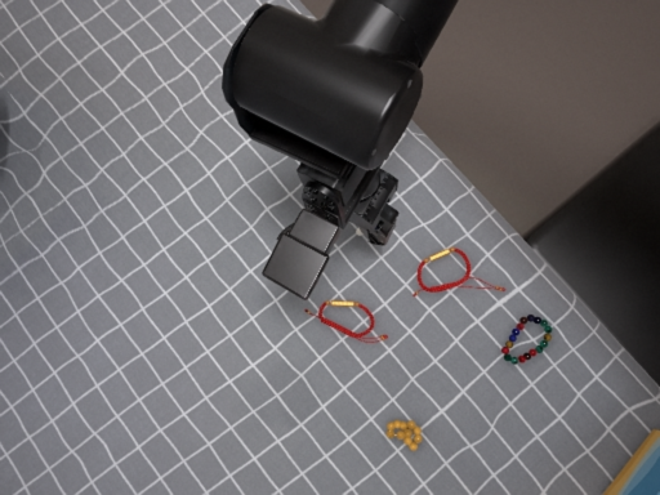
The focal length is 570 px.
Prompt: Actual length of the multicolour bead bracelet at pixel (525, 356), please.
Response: 70 mm

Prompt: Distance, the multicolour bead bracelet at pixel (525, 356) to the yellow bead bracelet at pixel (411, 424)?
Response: 173 mm

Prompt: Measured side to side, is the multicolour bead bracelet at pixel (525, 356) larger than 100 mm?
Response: No

